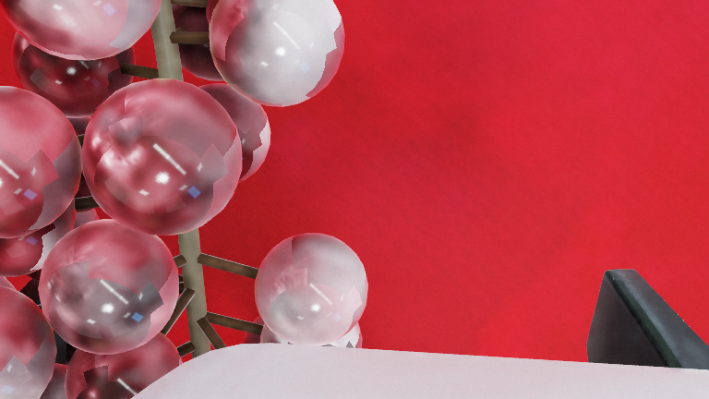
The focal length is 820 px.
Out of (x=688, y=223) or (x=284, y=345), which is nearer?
(x=284, y=345)

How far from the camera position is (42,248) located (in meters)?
0.110

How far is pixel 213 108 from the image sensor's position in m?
0.093

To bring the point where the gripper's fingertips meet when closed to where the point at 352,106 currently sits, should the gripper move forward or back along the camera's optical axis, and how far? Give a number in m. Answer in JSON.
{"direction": "forward", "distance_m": 0.113}

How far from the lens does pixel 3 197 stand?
0.296 feet

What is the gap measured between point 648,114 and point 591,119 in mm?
20

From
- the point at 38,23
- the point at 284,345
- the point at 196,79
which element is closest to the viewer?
the point at 284,345

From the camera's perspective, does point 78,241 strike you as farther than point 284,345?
Yes

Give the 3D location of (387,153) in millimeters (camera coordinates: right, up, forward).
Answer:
(11, 15, 271)

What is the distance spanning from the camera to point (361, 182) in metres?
0.270

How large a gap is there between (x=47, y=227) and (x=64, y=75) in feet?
0.068

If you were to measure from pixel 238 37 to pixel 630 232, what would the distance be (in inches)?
8.28

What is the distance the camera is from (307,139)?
269mm

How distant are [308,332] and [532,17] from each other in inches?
7.51

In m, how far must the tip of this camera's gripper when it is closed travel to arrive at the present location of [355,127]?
0.120

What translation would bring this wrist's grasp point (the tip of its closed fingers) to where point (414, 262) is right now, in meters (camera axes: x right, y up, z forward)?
(0.023, -0.001, 0.110)

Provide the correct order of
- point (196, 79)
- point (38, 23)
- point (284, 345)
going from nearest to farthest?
point (284, 345)
point (38, 23)
point (196, 79)

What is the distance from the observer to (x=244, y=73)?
0.319 ft

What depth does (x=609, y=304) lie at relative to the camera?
14.9 centimetres

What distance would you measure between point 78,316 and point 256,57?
37 mm

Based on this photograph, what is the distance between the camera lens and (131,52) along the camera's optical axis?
0.386 feet

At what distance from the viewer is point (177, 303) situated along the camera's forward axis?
126 mm

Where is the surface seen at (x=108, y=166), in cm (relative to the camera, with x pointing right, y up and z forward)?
(-2.7, 0.4, 8.9)

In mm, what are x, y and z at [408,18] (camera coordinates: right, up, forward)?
(18, 61, 275)

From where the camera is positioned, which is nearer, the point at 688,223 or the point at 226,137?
the point at 226,137

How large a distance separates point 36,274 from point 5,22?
0.154 m

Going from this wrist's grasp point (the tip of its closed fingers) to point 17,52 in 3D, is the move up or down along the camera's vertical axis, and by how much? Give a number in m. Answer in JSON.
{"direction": "up", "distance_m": 0.040}
